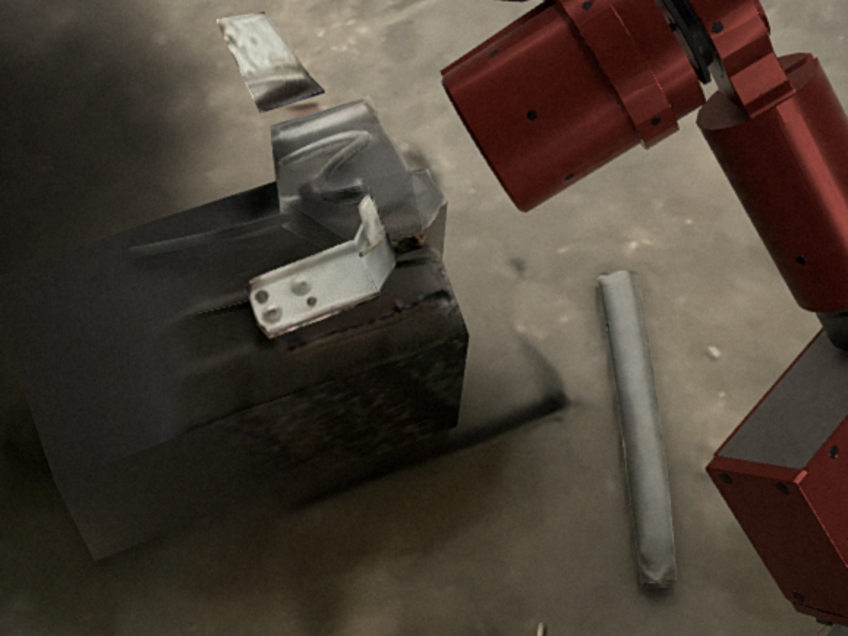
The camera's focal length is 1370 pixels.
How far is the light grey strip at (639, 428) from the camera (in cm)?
80.8
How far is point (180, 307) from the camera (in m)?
0.716
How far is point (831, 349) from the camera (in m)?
0.491
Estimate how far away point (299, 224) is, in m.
0.729
